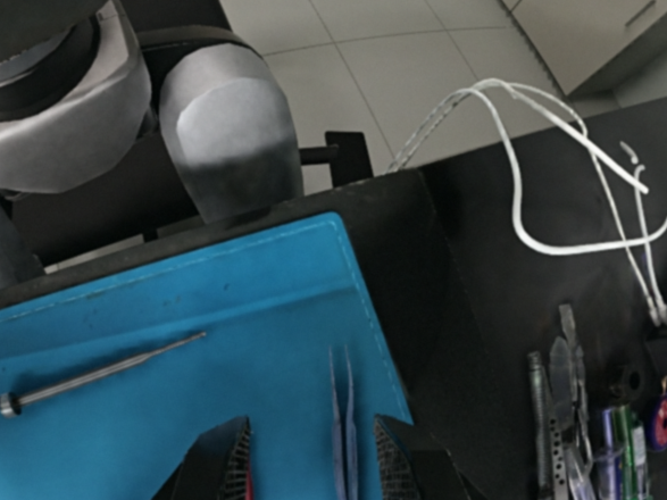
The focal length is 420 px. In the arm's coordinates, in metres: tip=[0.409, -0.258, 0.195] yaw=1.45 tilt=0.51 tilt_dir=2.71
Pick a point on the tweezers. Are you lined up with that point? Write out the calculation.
Tweezers: at (336, 448)
Where the gripper would land: (264, 387)
Offset right in the image ≈ 0.033 m
Offset up in the image ≈ -0.029 m
Image right, in the arm's axes = (cos(yaw), sin(yaw)) = (cos(1.45), sin(1.45)) = (0.121, 0.993)
Image up, in the arm's axes = (-sin(yaw), cos(yaw)) = (-0.993, 0.121)
Move = offset right * image right + offset up * image up = 0.033 * (0.121, 0.993) + (-0.029) * (-0.993, 0.121) = (0.033, 0.029) m
New position = tip + move = (0.409, -0.258) + (0.033, 0.029) = (0.442, -0.229) m
Length of the move = sqrt(0.033^2 + 0.029^2) = 0.044 m
Lined up (within 0.02 m)? 0.044 >= 0.02, so no
